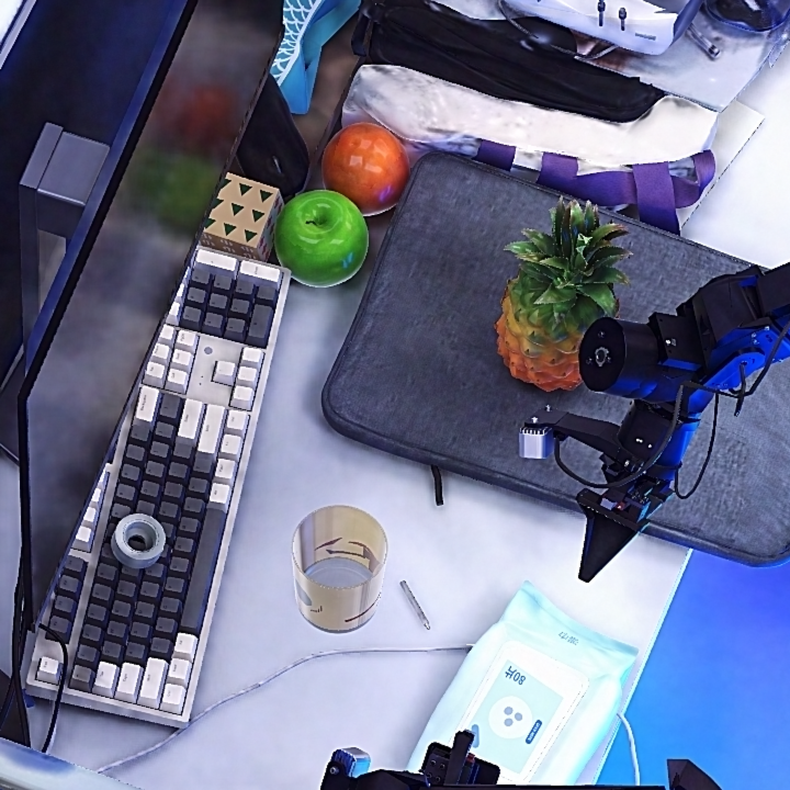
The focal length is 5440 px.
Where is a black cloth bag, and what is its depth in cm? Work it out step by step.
Pixel: (442, 56)
Edges: (356, 23), (652, 85)
Apparent span = √((652 − 356)² + (85 − 23)²) = 302 px
True span ≈ 26.7 cm
Distance from the camera = focal length × true span ÷ apparent span = 5440 × 26.7 ÷ 302 = 481.0 cm
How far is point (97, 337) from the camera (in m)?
4.236
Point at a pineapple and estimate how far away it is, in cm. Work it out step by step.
Pixel: (563, 277)
Edges: (505, 287), (619, 301)
Apparent span = √((619 − 505)² + (301 − 287)²) = 115 px
True span ≈ 9.8 cm
Distance from the camera = focal length × true span ÷ apparent span = 5440 × 9.8 ÷ 115 = 463.6 cm
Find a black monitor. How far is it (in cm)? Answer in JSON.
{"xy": [184, 145], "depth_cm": 436.2}
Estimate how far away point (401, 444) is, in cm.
463.2
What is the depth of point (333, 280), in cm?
470.2
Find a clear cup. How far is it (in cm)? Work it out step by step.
Pixel: (323, 541)
Edges: (339, 504), (339, 633)
Apparent span = 633 − 504 = 129 px
True span ≈ 11.2 cm
Distance from the camera = focal length × true span ÷ apparent span = 5440 × 11.2 ÷ 129 = 472.3 cm
